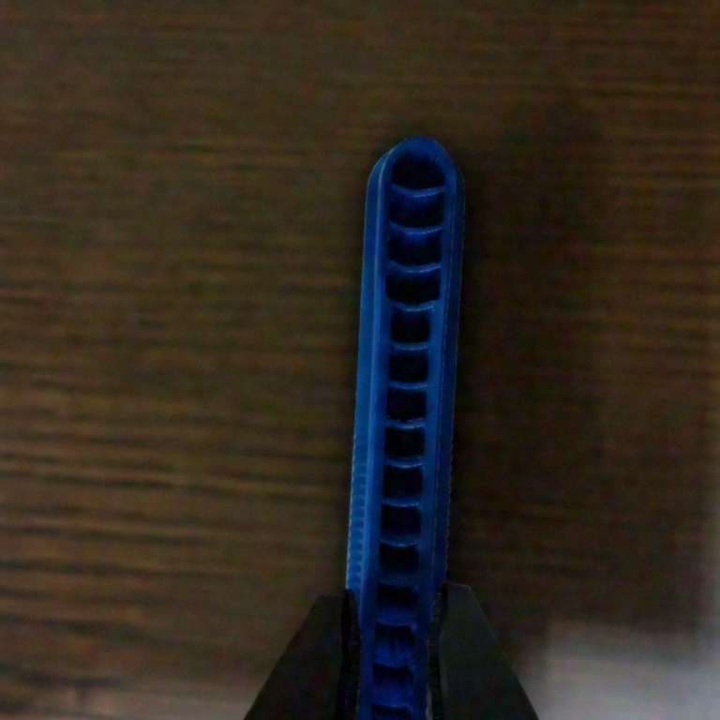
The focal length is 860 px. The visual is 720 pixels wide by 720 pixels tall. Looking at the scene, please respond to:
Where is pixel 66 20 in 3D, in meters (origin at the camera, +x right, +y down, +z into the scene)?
(-0.039, -0.045, 0.115)

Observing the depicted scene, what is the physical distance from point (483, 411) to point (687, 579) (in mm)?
33

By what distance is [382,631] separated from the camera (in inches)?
3.99

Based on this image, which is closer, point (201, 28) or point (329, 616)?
point (329, 616)

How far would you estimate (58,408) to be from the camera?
0.377ft

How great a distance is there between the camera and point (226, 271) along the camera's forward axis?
11.3 cm

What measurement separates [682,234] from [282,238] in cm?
5.0

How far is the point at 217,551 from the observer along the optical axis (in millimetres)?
113

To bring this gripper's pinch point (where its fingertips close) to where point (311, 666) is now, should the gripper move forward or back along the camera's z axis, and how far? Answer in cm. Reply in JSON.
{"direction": "back", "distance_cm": 2.2}

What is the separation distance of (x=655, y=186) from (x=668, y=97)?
0.44 inches

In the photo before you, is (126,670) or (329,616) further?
(126,670)

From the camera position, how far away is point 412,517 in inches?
4.02

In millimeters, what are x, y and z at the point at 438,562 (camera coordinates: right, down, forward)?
(9, 23, 98)

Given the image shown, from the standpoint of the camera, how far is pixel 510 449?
109 mm

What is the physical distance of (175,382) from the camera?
0.11 m

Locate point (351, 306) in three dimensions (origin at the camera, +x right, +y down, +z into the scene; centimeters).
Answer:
(-0.1, -0.7, 11.1)

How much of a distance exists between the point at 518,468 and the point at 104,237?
62 millimetres

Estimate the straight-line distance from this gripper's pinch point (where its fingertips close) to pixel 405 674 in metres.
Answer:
0.006

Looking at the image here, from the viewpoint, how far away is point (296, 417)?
4.40 inches

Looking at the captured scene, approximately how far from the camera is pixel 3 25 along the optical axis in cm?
11.6

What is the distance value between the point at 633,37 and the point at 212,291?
0.06 meters

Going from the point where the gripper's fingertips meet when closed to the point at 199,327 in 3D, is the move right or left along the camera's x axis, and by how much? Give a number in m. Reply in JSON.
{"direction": "left", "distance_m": 0.024}

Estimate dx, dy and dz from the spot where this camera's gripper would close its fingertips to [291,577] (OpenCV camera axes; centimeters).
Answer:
(-1.2, -0.5, 1.4)
